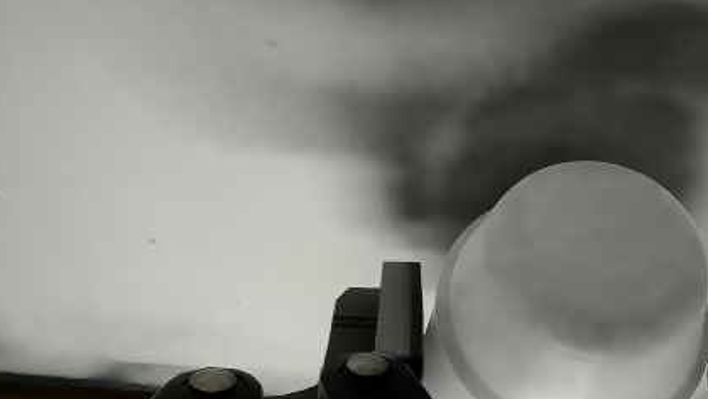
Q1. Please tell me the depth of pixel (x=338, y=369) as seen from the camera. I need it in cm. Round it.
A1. About 12 centimetres.

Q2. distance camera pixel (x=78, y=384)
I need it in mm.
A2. About 268 millimetres.

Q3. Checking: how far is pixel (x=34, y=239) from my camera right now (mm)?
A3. About 183 millimetres.

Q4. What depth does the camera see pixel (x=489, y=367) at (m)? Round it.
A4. About 0.13 metres.

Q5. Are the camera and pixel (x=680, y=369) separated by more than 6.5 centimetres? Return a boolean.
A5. True

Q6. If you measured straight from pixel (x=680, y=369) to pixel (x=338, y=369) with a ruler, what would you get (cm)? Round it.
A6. About 4 centimetres.

